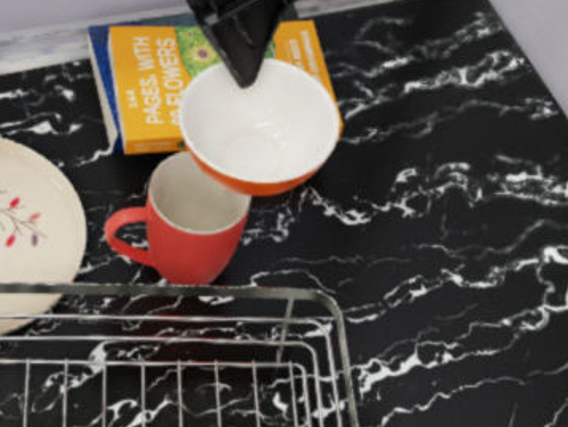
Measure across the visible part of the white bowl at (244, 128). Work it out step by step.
True size ≈ 11.7 cm
Edge pixels: (181, 135), (338, 119)
Apparent size = √((338 − 181)² + (135 − 119)²) = 158 px
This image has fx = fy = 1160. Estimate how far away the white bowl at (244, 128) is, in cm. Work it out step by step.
Depth = focal length × true size / apparent size = 1160 × 11.7 / 158 = 85.9 cm
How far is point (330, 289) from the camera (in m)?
1.009
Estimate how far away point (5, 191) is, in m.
1.025
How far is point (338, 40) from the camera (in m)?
1.187
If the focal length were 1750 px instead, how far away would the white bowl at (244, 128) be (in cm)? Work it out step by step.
Depth = focal length × true size / apparent size = 1750 × 11.7 / 158 = 129.6 cm
